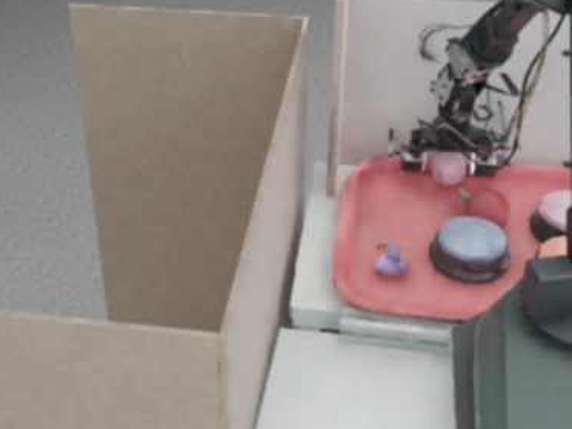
Would the blue button near [483, 245] go between two walls 5cm apart? Yes or no? Answer: no
What distance is the red plush vegetable from the camera at? Give it in centimeters. A rough figure will do. Answer: Depth: 104cm.
